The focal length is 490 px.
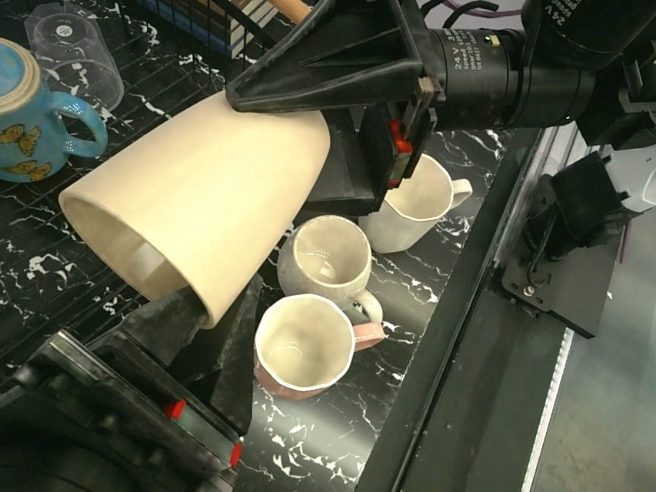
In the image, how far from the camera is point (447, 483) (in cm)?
49.2

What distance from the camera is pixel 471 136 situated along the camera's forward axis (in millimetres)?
696

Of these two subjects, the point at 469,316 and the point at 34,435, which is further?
the point at 469,316

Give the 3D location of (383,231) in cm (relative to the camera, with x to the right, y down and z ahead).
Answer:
(6.0, -1.5, 52.0)

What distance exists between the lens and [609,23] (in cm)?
22.0

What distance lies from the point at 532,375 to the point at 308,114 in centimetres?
46.6

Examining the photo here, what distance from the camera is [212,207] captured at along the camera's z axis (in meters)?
0.183

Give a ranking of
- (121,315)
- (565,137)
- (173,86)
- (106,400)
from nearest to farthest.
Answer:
(106,400) → (121,315) → (173,86) → (565,137)

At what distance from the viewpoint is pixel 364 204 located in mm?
288

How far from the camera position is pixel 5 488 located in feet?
0.465

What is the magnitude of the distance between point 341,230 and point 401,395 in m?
0.194

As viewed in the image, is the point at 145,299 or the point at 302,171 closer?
the point at 302,171

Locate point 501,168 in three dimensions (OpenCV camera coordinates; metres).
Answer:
(0.252, -0.112, 0.697)

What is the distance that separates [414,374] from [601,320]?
0.874 ft

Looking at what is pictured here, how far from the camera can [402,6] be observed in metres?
0.251

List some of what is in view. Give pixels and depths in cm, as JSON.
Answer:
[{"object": "beige cup", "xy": [166, 190], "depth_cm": 17.7}, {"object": "black wire dish rack", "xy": [26, 343], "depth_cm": 33.0}, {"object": "blue cup", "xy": [8, 124], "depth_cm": 42.7}]

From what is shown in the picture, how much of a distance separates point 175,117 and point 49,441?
0.129 meters

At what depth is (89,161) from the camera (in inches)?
21.97
